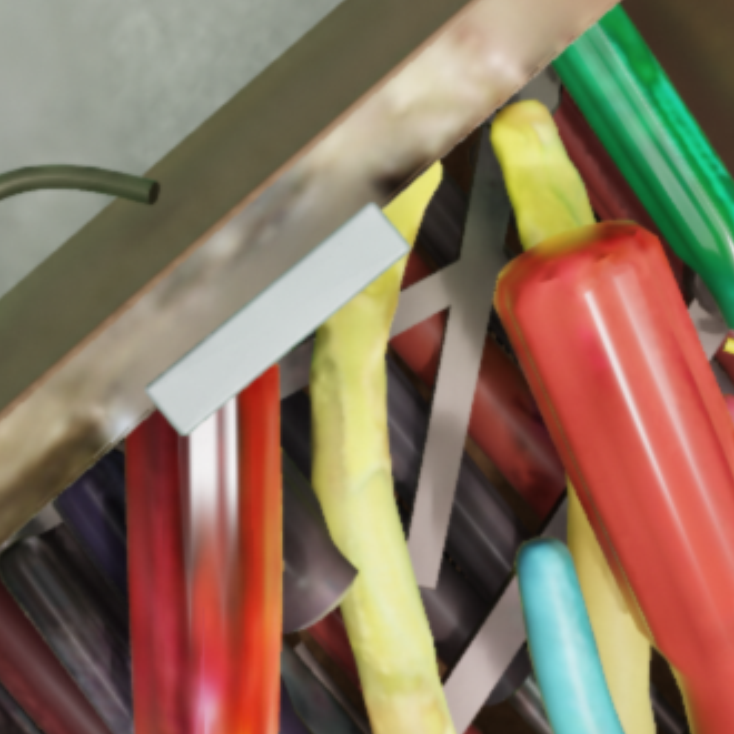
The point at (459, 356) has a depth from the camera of 266 millimetres.
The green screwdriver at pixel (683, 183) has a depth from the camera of 251 millimetres.
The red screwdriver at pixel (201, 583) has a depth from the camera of 218 millimetres.
